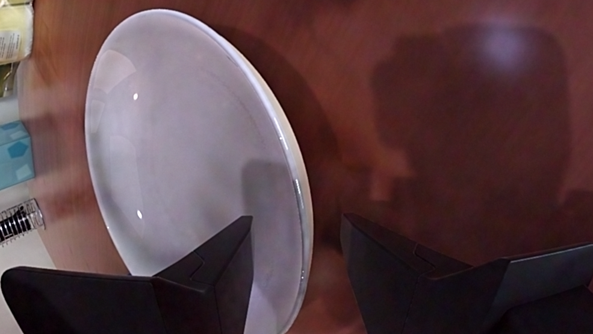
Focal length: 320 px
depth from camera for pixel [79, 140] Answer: 29.5 cm
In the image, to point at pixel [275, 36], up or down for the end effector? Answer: up
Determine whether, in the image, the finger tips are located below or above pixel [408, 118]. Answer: below
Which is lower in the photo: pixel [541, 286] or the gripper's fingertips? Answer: pixel [541, 286]
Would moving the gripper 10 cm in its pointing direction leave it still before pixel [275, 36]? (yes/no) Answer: no
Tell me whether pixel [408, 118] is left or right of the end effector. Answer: right
